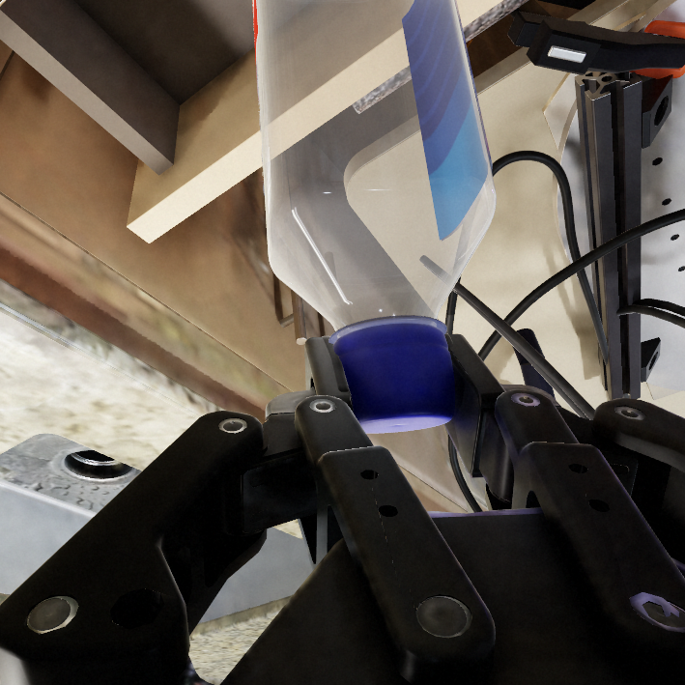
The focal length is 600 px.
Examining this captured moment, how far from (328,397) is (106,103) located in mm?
250

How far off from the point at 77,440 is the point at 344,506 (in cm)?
39.7

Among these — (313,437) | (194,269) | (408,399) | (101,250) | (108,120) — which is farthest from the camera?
(194,269)

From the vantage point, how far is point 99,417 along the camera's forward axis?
0.412 metres

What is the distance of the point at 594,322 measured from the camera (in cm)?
46.6

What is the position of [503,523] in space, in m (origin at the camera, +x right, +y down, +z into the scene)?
(0.025, 0.028, 0.097)

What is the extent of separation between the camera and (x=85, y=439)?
432mm

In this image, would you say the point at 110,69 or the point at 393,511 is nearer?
the point at 393,511

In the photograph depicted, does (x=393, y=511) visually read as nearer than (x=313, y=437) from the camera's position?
Yes

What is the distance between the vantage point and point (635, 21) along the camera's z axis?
0.313 meters

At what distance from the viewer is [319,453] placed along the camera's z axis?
0.108 meters

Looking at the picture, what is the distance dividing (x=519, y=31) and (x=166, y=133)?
201 mm

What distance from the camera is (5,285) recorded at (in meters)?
0.321

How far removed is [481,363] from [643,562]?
0.240 feet

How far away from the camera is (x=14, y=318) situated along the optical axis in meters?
0.323

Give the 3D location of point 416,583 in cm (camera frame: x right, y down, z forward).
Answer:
(0.9, 2.9, 7.6)

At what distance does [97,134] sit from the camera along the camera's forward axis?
1.643 feet
